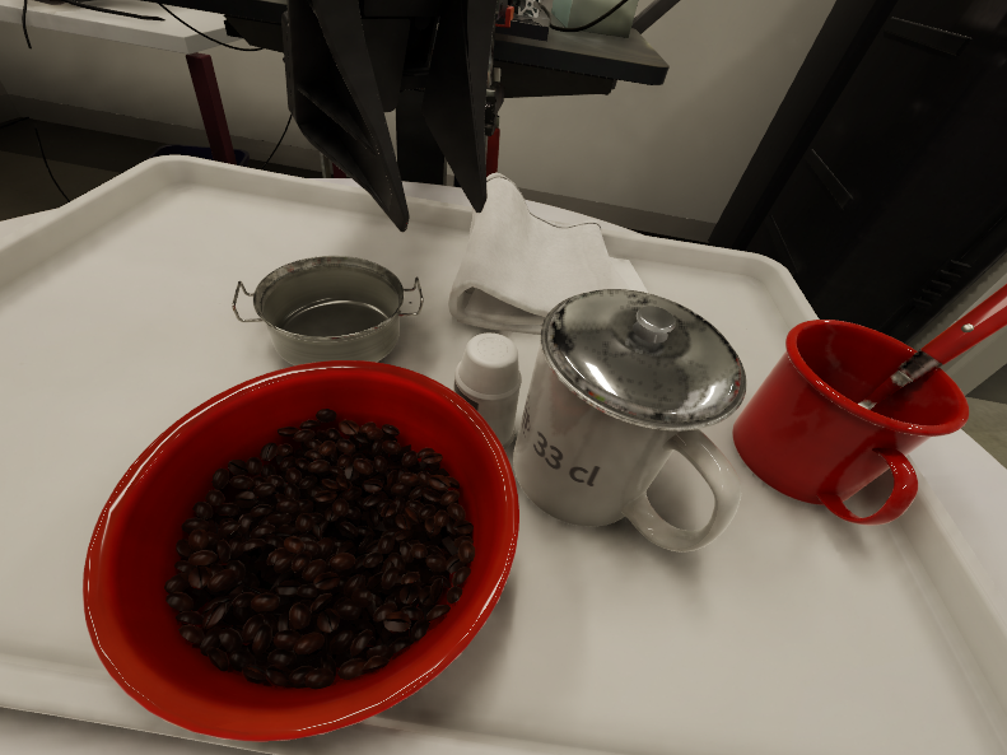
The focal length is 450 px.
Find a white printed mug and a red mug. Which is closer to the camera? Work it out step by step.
White printed mug: pixel (616, 467), depth ≈ 20.8 cm
Red mug: pixel (821, 464), depth ≈ 25.4 cm
Depths: 20.8 < 25.4
Closer to the camera: white printed mug
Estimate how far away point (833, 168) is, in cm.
135.0
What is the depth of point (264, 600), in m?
0.179
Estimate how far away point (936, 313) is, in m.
1.231
